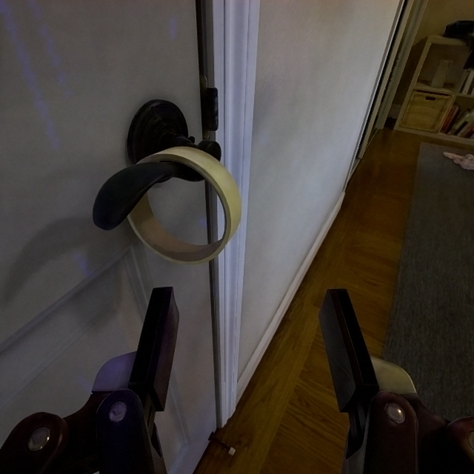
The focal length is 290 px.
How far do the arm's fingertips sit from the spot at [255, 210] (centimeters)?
37.1 centimeters

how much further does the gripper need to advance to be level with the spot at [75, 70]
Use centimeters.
10.6 centimeters

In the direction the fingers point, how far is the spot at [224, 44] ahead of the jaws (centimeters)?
22.1 centimeters

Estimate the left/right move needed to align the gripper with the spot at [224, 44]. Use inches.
0.6 inches to the left

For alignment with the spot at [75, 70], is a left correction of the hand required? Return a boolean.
true

